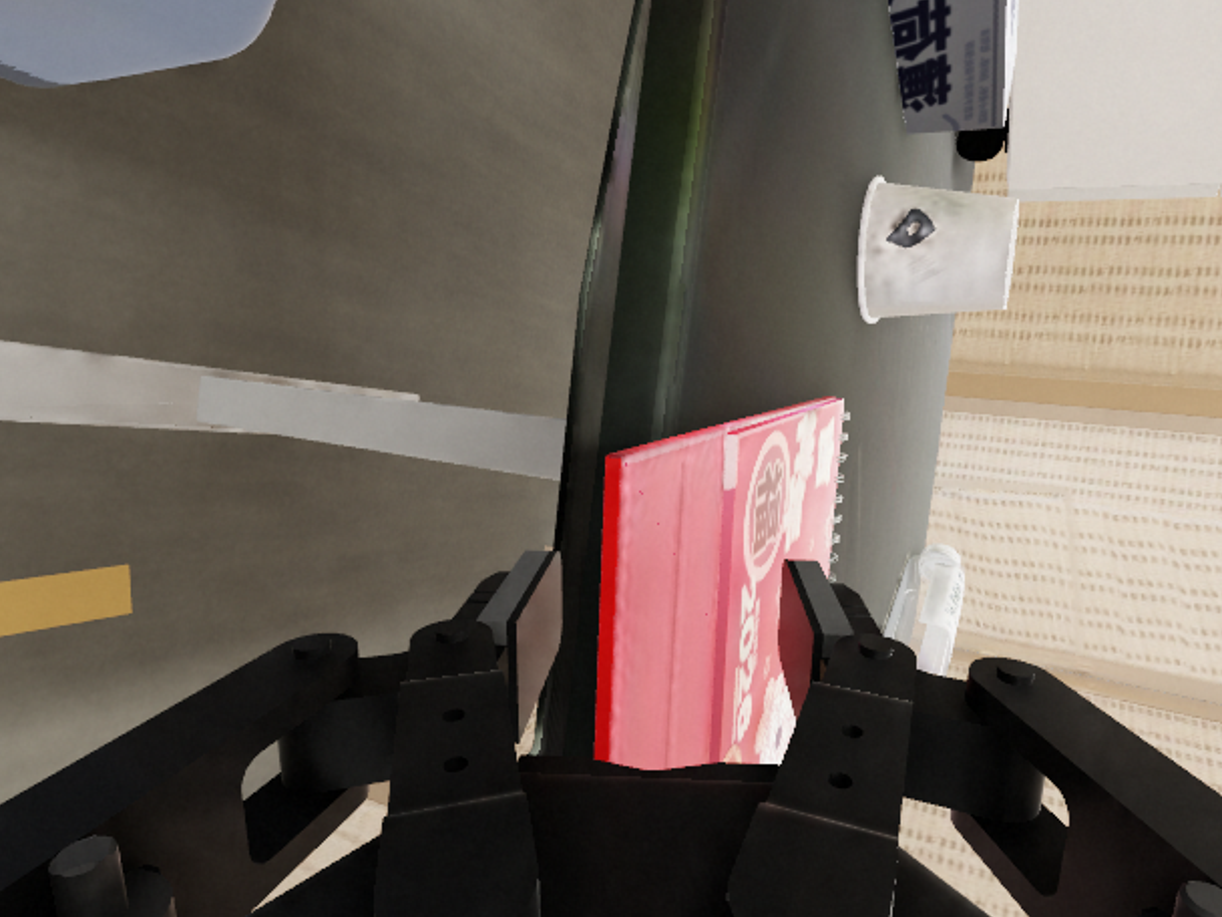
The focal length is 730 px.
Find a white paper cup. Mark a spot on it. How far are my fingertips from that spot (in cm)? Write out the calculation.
Where the fingertips would meet: pixel (669, 607), depth ~ 15.1 cm
White paper cup: pixel (907, 262), depth ~ 37.1 cm
Ahead = object depth - fingertip depth = 37.1 - 15.1 = 22.0 cm
Right of the fingertips ~ 11.9 cm
Down from the fingertips ~ -13.1 cm
Total distance = sqrt(ahead**2 + right**2 + down**2) = sqrt(22.0**2 + 11.9**2 + (-13.1)**2) = 28.2 cm
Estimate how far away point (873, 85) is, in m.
0.366
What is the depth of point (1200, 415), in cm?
108.1
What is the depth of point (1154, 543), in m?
1.065
